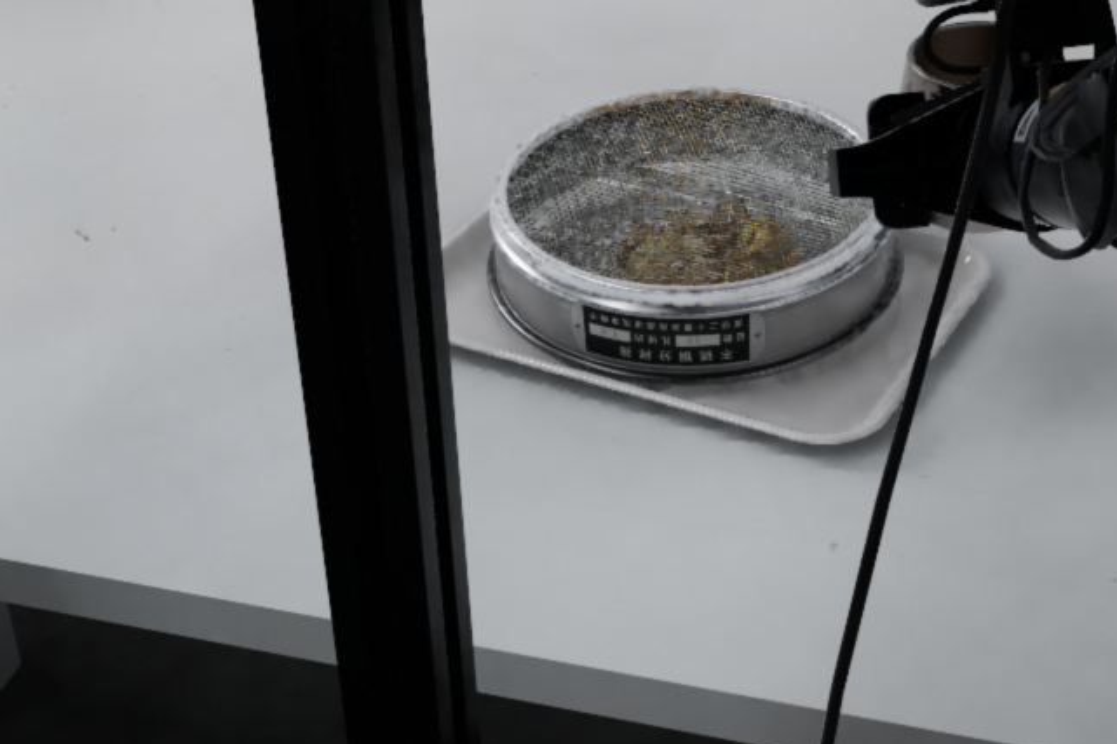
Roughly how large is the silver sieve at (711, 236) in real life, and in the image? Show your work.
Physical span ≈ 19.3 cm
Edge pixels: (493, 236), (899, 236)
Apparent span = 899 - 493 = 406 px
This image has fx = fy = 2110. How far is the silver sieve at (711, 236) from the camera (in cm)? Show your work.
Distance = focal length × physical span / apparent span = 2110 × 19.3 / 406 = 100.3 cm
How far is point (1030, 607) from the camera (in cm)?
84.2
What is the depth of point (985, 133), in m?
0.550
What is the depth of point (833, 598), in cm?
85.0
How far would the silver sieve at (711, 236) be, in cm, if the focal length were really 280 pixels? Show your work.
Distance = focal length × physical span / apparent span = 280 × 19.3 / 406 = 13.3 cm
